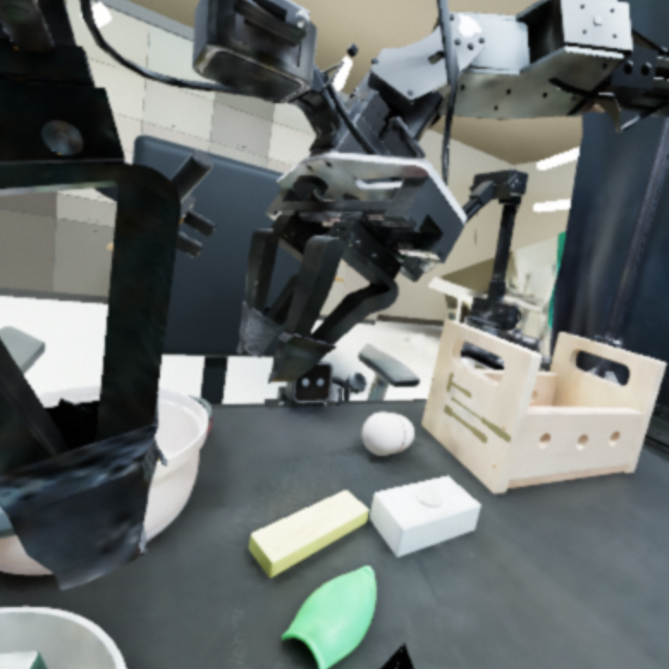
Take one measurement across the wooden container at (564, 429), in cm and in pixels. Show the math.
True span ≈ 23.3 cm
Edge pixels: (430, 390), (644, 438)
Span in the image = √((644 - 430)² + (438 - 390)²) = 219 px
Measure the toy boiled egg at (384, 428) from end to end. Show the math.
True span ≈ 3.8 cm
Edge pixels: (384, 412), (384, 455)
Span in the image = 455 - 412 = 43 px
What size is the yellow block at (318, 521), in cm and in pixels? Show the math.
True span ≈ 7.5 cm
Edge pixels: (256, 558), (357, 499)
Span in the image = √((357 - 256)² + (558 - 499)²) = 117 px
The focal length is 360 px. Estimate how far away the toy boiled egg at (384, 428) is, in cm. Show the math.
Distance from the camera = focal length × true span / span in the image = 360 × 3.8 / 43 = 31.8 cm
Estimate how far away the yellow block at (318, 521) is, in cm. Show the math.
Distance from the camera = focal length × true span / span in the image = 360 × 7.5 / 117 = 23.1 cm
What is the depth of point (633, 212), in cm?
72.2
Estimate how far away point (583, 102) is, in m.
0.252
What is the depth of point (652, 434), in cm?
49.0
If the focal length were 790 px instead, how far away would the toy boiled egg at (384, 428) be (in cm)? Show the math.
Distance from the camera = focal length × true span / span in the image = 790 × 3.8 / 43 = 69.8 cm
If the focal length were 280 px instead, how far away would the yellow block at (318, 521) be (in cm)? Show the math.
Distance from the camera = focal length × true span / span in the image = 280 × 7.5 / 117 = 17.9 cm
